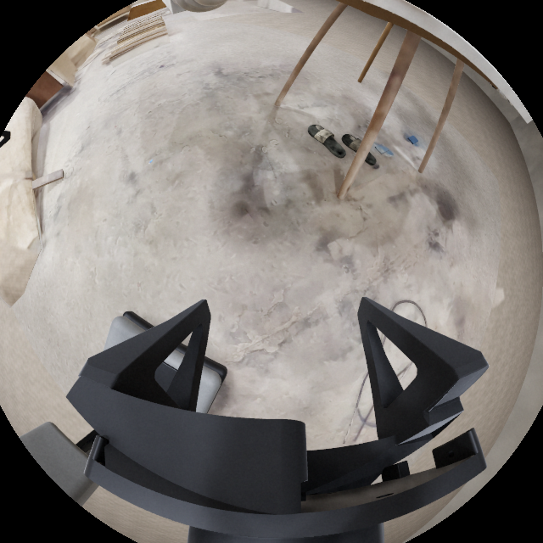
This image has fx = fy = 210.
dist the flat bar at (55,176) to the spot at (52,310) (mm):
905
the spot at (358,332) depth (mm):
859
camera-to-flat bar at (55,176) distance (mm):
761
distance camera to the spot at (394,268) (mm):
911
measured depth of the spot at (52,310) (mm):
726
depth to the spot at (344,279) (mm):
881
sensor-to-spot at (209,114) distance (mm):
938
